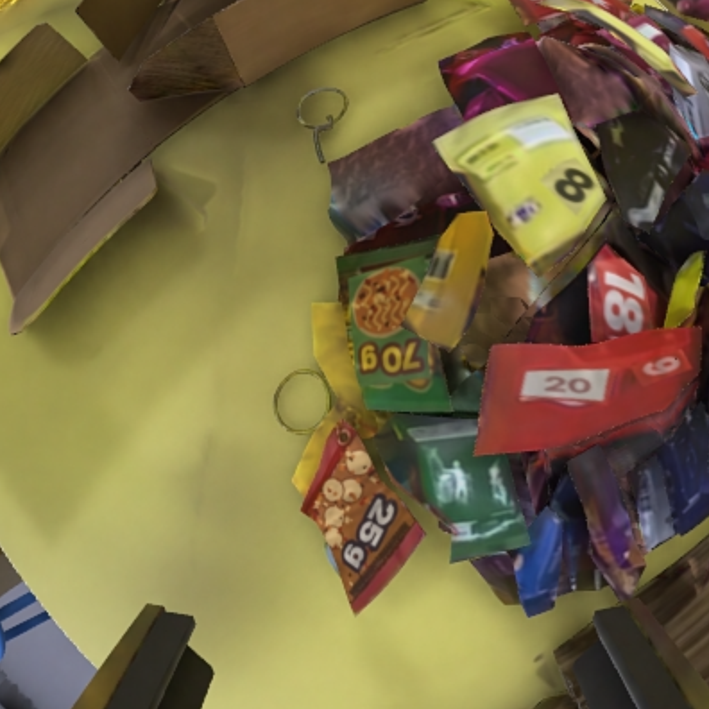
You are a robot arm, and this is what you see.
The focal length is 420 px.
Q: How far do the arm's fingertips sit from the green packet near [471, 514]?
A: around 2.2 inches
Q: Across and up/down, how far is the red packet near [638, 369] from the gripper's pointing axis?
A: right by 2.8 inches and up by 2.1 inches
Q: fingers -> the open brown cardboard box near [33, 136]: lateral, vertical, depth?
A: left by 8.1 inches, up by 7.3 inches and forward by 4.4 inches
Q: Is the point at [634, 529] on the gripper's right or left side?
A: right
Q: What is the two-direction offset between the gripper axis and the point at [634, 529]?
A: right by 4.2 inches and down by 0.8 inches
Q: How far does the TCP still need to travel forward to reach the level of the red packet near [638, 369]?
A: around 1.1 inches
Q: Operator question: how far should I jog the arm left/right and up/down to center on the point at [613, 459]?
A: right by 3.2 inches and up by 0.7 inches
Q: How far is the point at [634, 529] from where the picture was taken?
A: around 6.1 inches
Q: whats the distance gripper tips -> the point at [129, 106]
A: around 9.8 inches
